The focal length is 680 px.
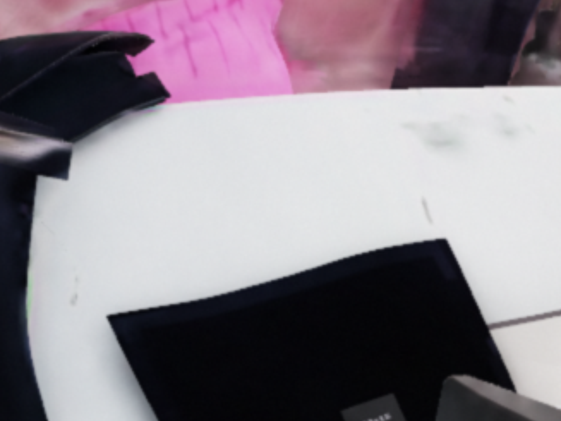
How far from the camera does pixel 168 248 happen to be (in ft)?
1.411

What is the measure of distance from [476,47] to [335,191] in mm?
654

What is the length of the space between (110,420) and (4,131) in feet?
0.599

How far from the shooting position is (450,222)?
488mm

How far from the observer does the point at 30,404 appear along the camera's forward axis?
0.322 metres

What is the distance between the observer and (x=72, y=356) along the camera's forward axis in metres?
0.372

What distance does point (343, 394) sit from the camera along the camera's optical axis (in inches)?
14.97

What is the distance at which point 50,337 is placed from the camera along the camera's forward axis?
1.234 feet

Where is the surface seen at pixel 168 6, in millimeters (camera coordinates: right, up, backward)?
(-135, 262, -833)

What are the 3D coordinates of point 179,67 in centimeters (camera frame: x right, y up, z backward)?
(-11.2, 16.3, -75.5)

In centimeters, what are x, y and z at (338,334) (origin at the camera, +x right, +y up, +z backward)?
(3.6, -7.3, -40.2)

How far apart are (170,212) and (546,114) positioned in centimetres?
36.3

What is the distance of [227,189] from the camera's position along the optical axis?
46.8cm

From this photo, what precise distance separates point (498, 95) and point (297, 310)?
1.027 ft

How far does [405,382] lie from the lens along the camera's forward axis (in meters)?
0.392

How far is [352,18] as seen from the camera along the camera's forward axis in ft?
3.382
